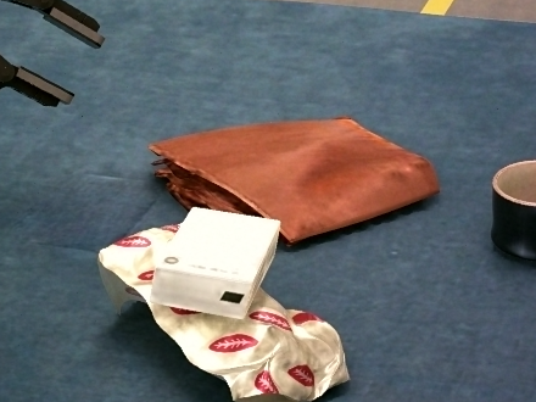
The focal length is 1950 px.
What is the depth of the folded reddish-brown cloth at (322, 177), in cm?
121.4
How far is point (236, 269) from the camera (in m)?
1.03
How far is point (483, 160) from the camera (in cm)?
126.4
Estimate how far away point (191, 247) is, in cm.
104.5
